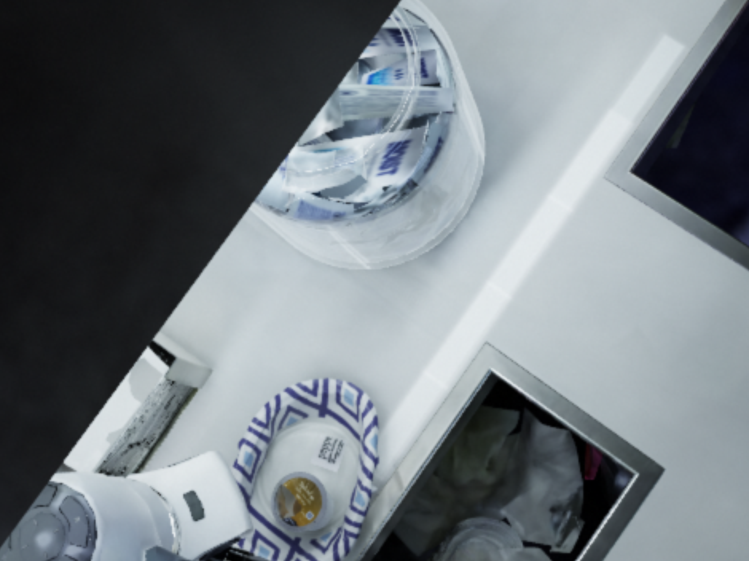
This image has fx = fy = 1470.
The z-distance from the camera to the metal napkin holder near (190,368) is 1.3 m.
